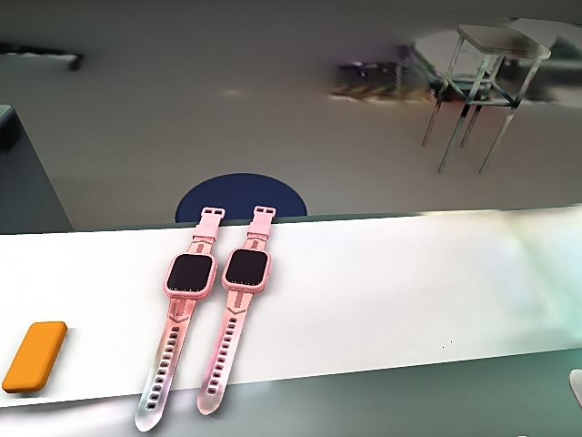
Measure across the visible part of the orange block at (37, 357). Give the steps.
True size: about 3.1 cm
Edges: (18, 349), (53, 365)
Size in pixels = sqrt((53 - 18)^2 + (365 - 349)^2) = 38 px
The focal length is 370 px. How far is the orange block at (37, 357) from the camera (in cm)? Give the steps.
Distance from the camera = focal length * true size / size in pixels = 370 * 3.1 / 38 = 30.2 cm
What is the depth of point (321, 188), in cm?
172.9
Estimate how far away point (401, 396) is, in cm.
31.2
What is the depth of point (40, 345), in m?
0.29
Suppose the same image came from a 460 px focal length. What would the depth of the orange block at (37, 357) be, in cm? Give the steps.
Distance from the camera = focal length * true size / size in pixels = 460 * 3.1 / 38 = 37.5 cm
